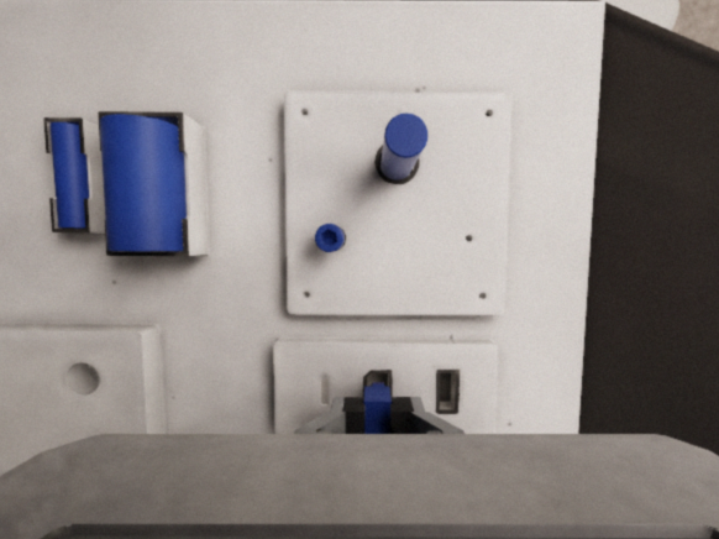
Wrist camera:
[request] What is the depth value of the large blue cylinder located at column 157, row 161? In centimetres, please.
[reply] 15.4
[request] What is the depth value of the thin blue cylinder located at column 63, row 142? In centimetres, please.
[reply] 16.8
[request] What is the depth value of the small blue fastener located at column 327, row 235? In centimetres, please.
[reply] 15.9
